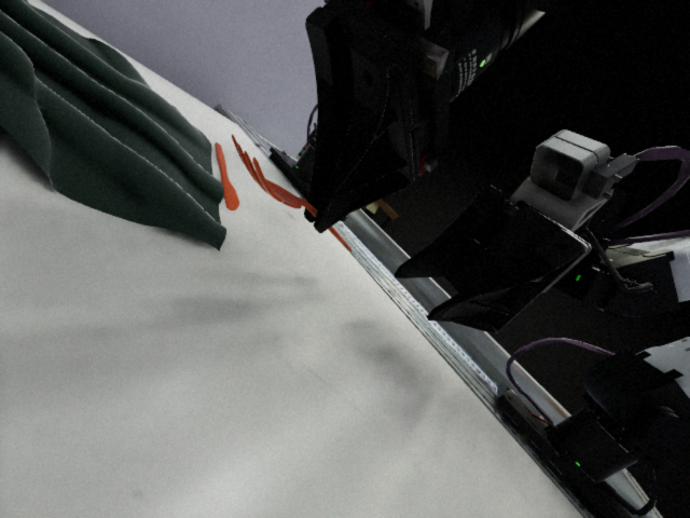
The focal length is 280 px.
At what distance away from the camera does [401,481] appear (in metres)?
0.162

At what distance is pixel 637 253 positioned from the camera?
0.289 m

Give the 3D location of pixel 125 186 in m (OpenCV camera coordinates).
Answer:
(-0.147, -0.049, 0.188)

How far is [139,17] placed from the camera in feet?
1.670

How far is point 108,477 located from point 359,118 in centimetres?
17.3

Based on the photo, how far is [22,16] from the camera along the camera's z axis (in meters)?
0.256

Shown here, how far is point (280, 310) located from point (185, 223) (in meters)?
0.092

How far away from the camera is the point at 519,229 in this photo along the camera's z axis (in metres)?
0.244

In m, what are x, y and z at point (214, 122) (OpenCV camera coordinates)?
(-0.239, -0.248, 0.508)

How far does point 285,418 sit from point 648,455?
40.5cm

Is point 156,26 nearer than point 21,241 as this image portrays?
No

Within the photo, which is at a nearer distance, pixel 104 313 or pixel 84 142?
pixel 104 313

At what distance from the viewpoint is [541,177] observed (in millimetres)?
240

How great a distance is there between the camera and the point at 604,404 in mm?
327

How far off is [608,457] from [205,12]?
950 mm

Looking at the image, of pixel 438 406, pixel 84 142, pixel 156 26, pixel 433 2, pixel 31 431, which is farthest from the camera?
pixel 156 26

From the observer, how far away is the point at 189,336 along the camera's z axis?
139mm
